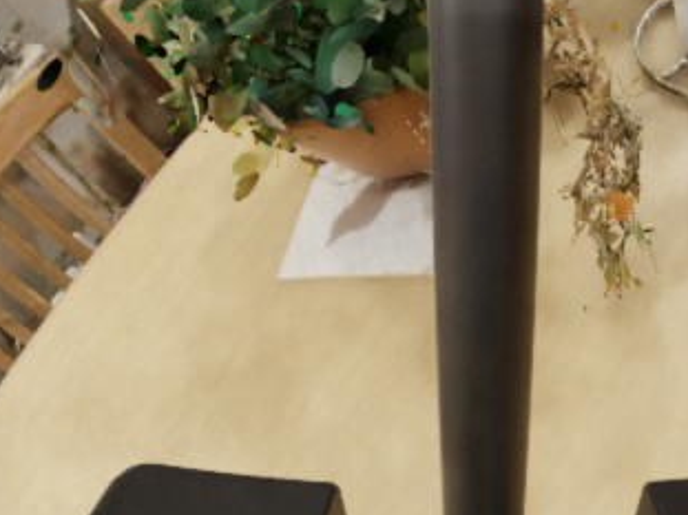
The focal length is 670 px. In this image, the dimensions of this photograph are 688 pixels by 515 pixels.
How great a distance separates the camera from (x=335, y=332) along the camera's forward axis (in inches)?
15.94

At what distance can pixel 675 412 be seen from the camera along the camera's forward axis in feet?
0.883

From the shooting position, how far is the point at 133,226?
0.603 m

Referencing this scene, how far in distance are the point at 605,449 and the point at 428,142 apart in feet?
0.683

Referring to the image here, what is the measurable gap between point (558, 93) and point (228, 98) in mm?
217

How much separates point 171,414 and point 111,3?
0.523 m

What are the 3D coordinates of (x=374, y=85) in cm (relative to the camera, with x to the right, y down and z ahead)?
(1.3, -7.7, 29.5)

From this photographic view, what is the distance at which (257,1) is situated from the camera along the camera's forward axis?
208mm

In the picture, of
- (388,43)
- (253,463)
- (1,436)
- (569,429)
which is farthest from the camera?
(1,436)

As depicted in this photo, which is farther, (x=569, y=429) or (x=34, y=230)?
(x=34, y=230)

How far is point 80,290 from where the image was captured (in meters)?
0.594

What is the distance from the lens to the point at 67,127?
1832 mm

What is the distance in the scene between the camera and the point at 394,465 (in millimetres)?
335

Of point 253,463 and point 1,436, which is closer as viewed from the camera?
point 253,463

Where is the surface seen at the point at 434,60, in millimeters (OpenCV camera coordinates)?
(12, -26, 87)

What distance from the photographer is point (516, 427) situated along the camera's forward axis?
0.351ft
